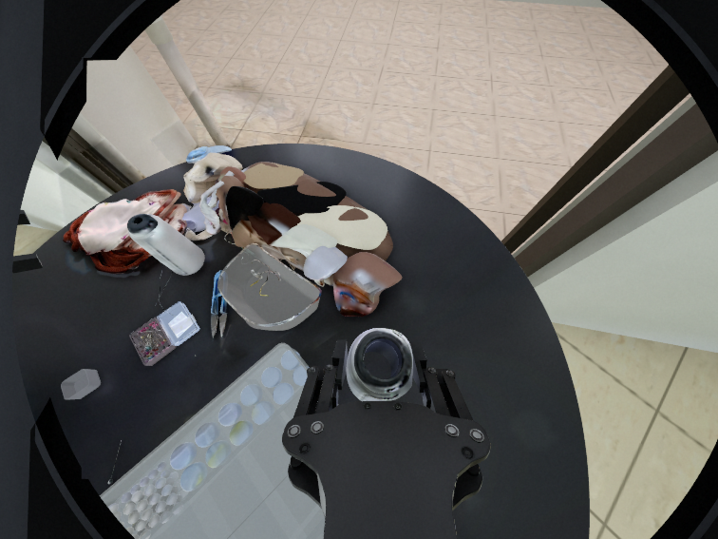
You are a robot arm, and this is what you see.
<question>Which is closest to the camera between pixel [309, 402] and pixel [378, 334]?
[A] pixel [309, 402]
[B] pixel [378, 334]</question>
<answer>A</answer>
<question>Which is closest to the camera between pixel [361, 287] and the white thread cone at pixel [367, 391]?
[A] the white thread cone at pixel [367, 391]
[B] pixel [361, 287]</question>
<answer>A</answer>
<question>Which is closest to the camera between pixel [27, 501] and pixel [689, 195]?
[A] pixel [689, 195]
[B] pixel [27, 501]</question>
<answer>B</answer>
<question>Let me check the distance from pixel [361, 287] to the white thread cone at pixel [367, 391].
[A] 204 mm
[B] 60 mm
[C] 33 mm
[D] 111 mm</question>
<answer>A</answer>
